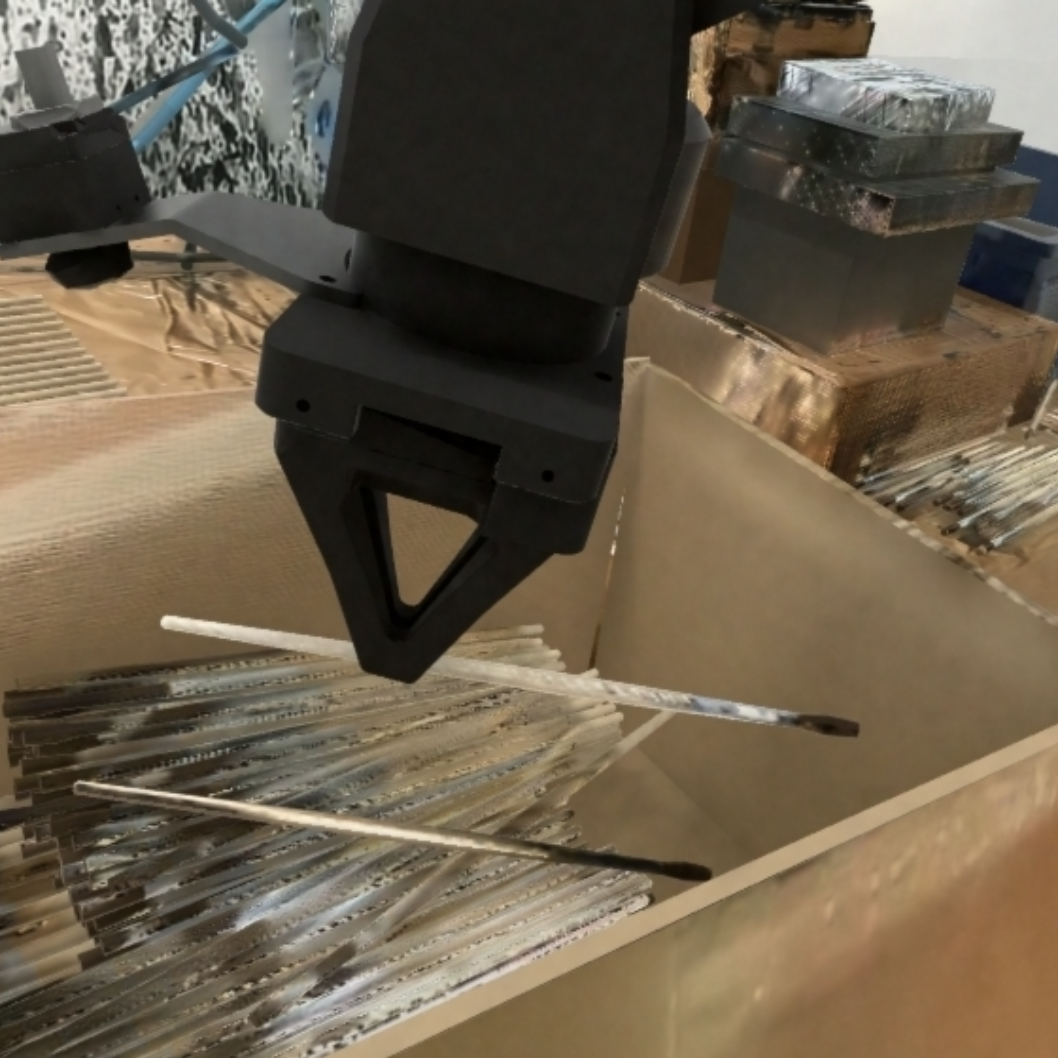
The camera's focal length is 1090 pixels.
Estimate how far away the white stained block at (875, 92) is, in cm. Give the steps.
True span ≈ 12.7 cm
Edge pixels: (780, 69), (987, 120)
Apparent span = sqrt((987 - 780)^2 + (120 - 69)^2) = 213 px
Distance from the camera = focal length * true span / apparent span = 1090 * 12.7 / 213 = 65.0 cm
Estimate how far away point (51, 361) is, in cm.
66.3
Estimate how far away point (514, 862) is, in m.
0.33
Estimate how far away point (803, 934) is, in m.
0.20
